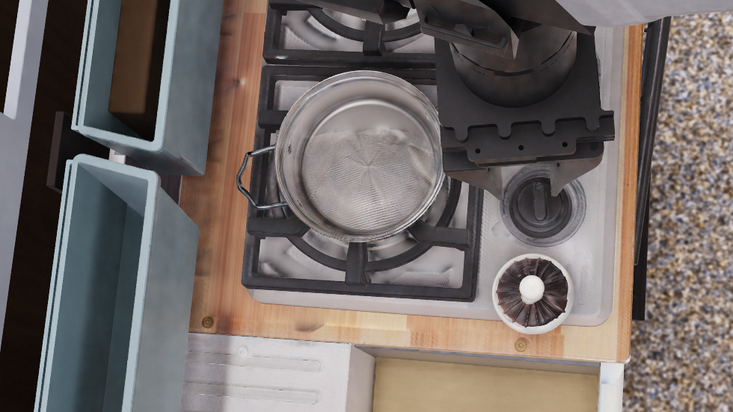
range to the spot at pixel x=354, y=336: 74.9 cm
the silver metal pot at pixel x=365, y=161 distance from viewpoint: 73.5 cm
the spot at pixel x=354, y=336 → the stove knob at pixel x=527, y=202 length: 12.9 cm
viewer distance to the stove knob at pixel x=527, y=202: 72.2 cm
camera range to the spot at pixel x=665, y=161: 127.4 cm
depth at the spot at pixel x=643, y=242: 112.3 cm
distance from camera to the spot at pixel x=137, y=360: 60.0 cm
